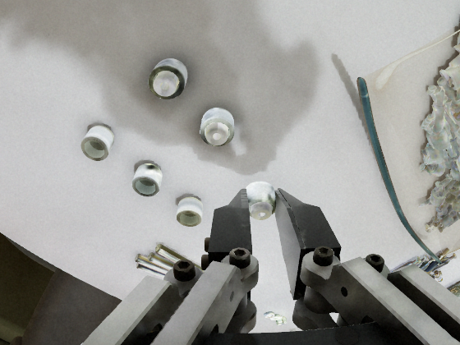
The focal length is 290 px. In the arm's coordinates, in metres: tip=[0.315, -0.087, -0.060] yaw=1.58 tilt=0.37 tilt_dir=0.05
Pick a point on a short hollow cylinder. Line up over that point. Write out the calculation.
Short hollow cylinder: pixel (143, 180)
Spot straight below the gripper: (256, 168)
Gap right in the picture: about -0.061 m
Gap up in the picture: about -0.001 m
Picture right, in the arm's axes = (cos(yaw), sin(yaw)) = (cos(1.58), sin(1.58)) = (-0.009, 1.000)
Picture up, in the arm's axes = (-sin(yaw), cos(yaw)) = (-1.000, -0.009)
Move = gap right * picture right + gap up * picture up = -0.061 * (-0.009, 1.000) + (-0.001) * (-1.000, -0.009) = (0.002, -0.061) m
Goal = tip + move = (0.315, -0.087) + (0.002, -0.061) = (0.317, -0.148) m
Distance to move = sqrt(0.002^2 + (-0.061)^2) = 0.061 m
Lined up to begin with (within 0.02 m)? 0.061 >= 0.02, so no
